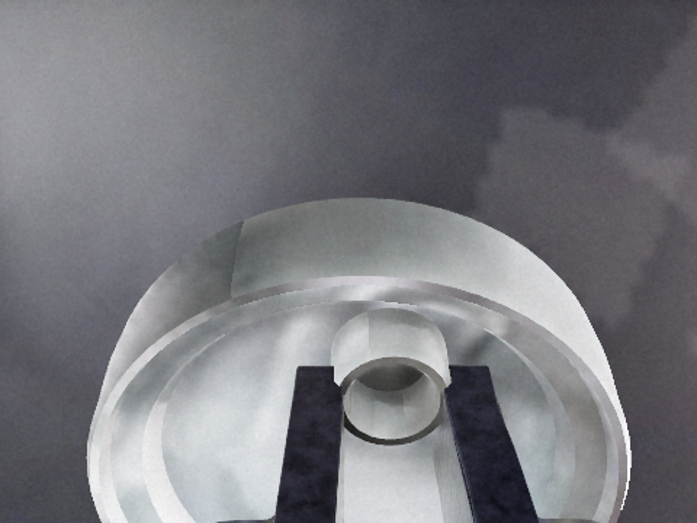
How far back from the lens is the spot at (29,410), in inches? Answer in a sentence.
The z-distance from the camera to the spot at (29,410) is 7.6 inches.
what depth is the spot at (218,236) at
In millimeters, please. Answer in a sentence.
From the viewpoint of this photo, the spot at (218,236) is 102 millimeters away.
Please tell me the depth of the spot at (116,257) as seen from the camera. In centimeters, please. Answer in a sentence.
The distance from the camera to the spot at (116,257) is 16.9 centimeters.
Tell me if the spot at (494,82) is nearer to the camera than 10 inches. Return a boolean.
True
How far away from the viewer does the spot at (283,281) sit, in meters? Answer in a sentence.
The range from the camera to the spot at (283,281) is 0.085 meters.
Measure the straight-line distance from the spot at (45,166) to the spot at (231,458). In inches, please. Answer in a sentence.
The actual distance between the spot at (45,166) and the spot at (231,458) is close to 3.6 inches.
